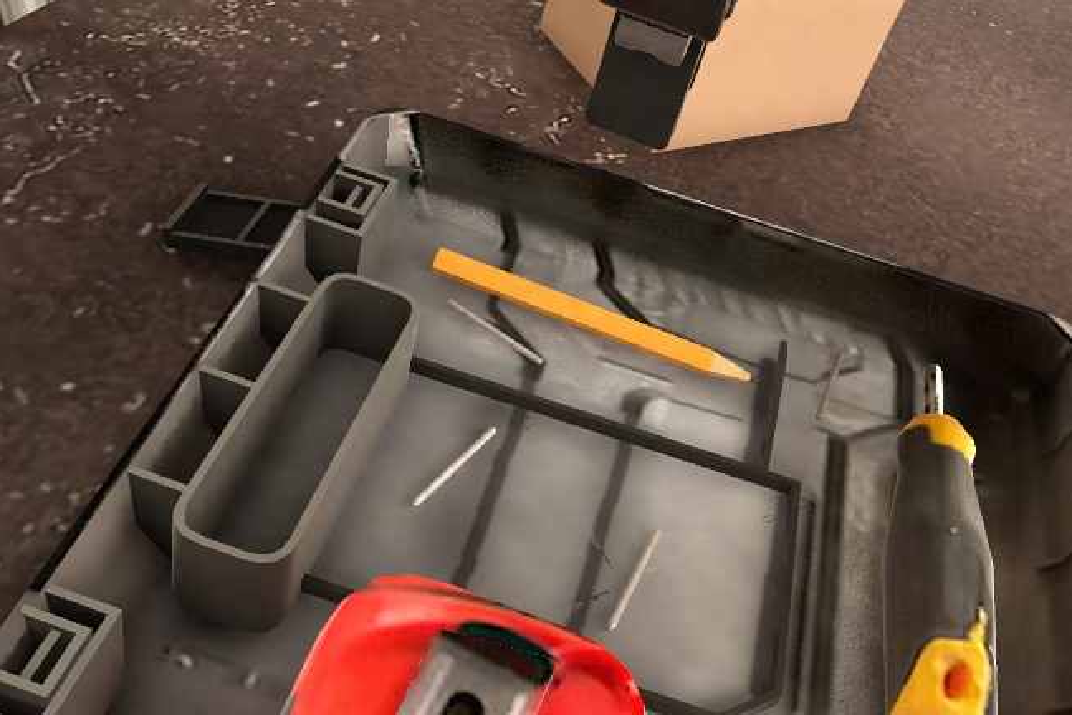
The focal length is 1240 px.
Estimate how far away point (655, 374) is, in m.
0.364
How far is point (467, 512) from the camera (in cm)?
31.3
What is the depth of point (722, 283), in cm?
39.3
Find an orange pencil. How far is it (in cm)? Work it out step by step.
Location: (593, 323)
Endpoints: (435, 259), (759, 381)
Size in the image = √((759 - 435)² + (381 - 259)²) = 346 px
Real size ≈ 10.3 cm
Distance from the camera = focal length × real size / size in the image = 1240 × 10.3 / 346 = 36.9 cm
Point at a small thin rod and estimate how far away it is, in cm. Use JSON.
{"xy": [619, 613], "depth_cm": 29.8}
